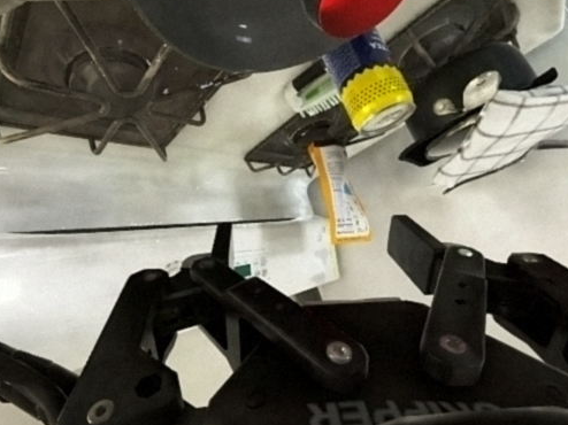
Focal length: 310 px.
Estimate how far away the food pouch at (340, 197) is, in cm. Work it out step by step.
Actual span ≈ 18.6 cm
Edge pixels: (326, 139), (352, 242)
Apparent span = √((352 - 326)² + (242 - 139)²) = 106 px
Distance from the camera = focal length × actual span / apparent span = 310 × 18.6 / 106 = 54.4 cm
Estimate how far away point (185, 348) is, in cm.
68.1
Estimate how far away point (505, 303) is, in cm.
11.1
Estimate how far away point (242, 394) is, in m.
0.068
